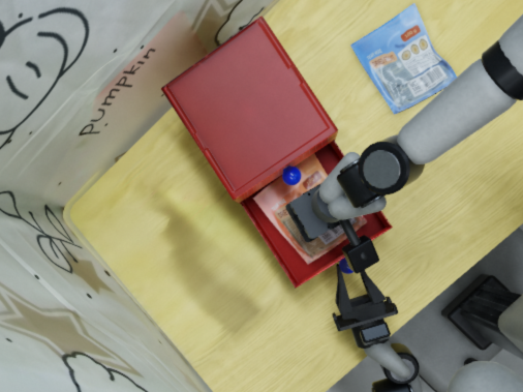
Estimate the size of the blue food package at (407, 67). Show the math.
True size ≈ 15.9 cm
Edge pixels: (382, 24), (426, 99)
Size in pixels = sqrt((426 - 382)^2 + (99 - 24)^2) = 87 px
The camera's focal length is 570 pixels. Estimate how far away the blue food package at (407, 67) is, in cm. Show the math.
Distance = focal length * true size / size in pixels = 570 * 15.9 / 87 = 104.2 cm
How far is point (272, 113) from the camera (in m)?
0.866
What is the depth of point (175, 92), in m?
0.890
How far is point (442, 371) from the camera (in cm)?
156.3
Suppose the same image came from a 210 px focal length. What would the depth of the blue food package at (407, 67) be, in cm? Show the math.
Distance = focal length * true size / size in pixels = 210 * 15.9 / 87 = 38.4 cm
